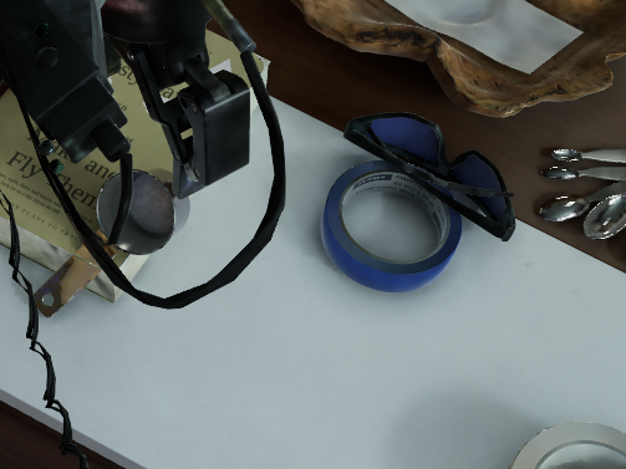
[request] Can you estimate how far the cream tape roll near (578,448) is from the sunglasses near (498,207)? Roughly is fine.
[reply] roughly 0.19 meters
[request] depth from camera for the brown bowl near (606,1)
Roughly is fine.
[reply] roughly 0.99 meters
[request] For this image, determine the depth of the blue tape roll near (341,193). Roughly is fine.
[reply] roughly 0.85 meters
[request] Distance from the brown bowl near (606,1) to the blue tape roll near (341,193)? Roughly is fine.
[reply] roughly 0.29 meters
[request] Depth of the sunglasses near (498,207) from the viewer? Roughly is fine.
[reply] roughly 0.88 meters
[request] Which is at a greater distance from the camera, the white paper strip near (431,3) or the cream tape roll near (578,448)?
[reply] the white paper strip
